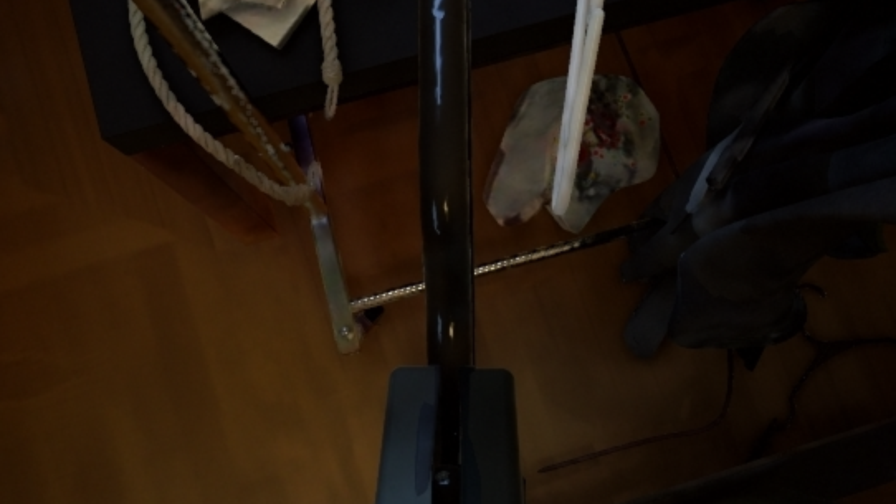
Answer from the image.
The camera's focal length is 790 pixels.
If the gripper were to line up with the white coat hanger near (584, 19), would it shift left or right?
right
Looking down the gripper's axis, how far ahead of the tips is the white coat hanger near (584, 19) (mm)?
388
